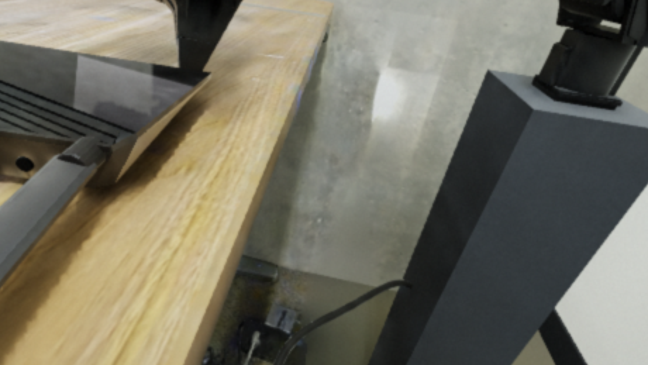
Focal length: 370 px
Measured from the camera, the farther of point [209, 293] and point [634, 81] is point [634, 81].
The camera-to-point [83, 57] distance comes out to 21 centimeters.
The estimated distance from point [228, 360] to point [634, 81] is 120 centimeters.
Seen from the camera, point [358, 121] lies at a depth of 101 centimeters.
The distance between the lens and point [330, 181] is 111 centimeters.
